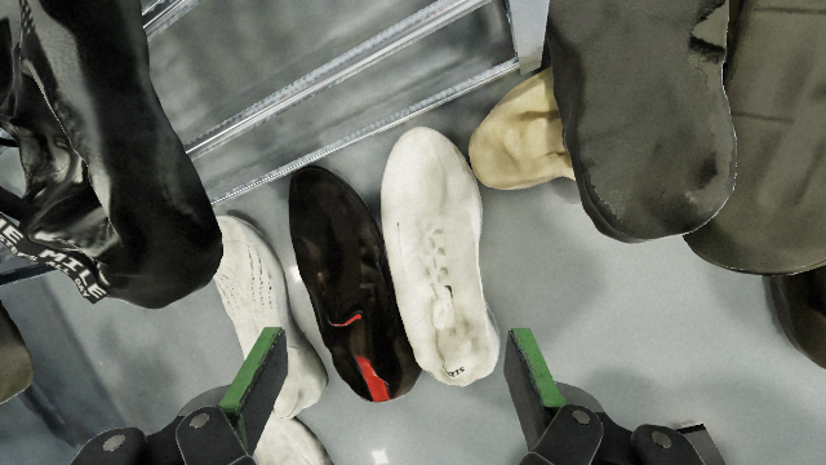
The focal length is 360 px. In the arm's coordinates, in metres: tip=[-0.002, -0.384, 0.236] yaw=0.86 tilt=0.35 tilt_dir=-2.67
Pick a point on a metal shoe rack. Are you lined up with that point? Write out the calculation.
Metal shoe rack: pixel (413, 31)
Going straight down, the gripper lands at: (468, 227)
Offset right in the image ≈ -0.001 m
Offset up in the image ≈ 0.122 m
Image right, in the arm's axes = (cos(yaw), sin(yaw)) = (cos(0.86), sin(0.86)) = (0.652, 0.758)
Image up, in the arm's axes = (-sin(yaw), cos(yaw)) = (-0.758, 0.652)
Move = offset right · image right + offset up · image up = -0.001 · (0.652, 0.758) + 0.122 · (-0.758, 0.652) = (-0.093, 0.079) m
Target = tip + move = (-0.002, -0.384) + (-0.093, 0.079) = (-0.095, -0.305) m
Distance to move = √((-0.093)² + 0.079²) = 0.122 m
Lined up (within 0.02 m)? 0.122 ≥ 0.02, so no
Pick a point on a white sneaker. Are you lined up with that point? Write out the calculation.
White sneaker: pixel (456, 342)
Going straight down, the gripper lands at: (468, 227)
Offset right in the image ≈ -0.004 m
Offset up in the image ≈ -0.109 m
Image right, in the arm's axes = (cos(yaw), sin(yaw)) = (cos(0.86), sin(0.86)) = (0.652, 0.758)
Image up, in the arm's axes = (-sin(yaw), cos(yaw)) = (-0.758, 0.652)
Move = offset right · image right + offset up · image up = -0.004 · (0.652, 0.758) + (-0.109) · (-0.758, 0.652) = (0.080, -0.074) m
Target = tip + move = (-0.002, -0.384) + (0.080, -0.074) = (0.078, -0.458) m
Distance to move = √(0.080² + (-0.074)²) = 0.109 m
Lined up (within 0.02 m)? 0.109 ≥ 0.02, so no
